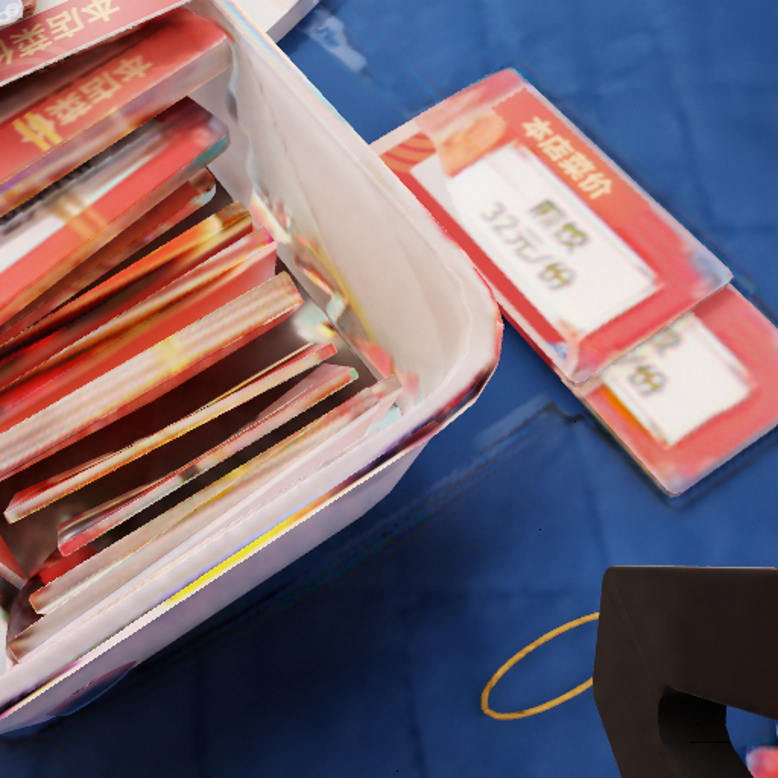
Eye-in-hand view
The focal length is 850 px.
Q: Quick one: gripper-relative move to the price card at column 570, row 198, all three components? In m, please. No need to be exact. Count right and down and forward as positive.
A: [+0.09, -0.05, +0.18]
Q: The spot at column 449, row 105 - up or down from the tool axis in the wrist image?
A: up
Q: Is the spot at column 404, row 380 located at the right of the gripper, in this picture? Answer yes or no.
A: yes
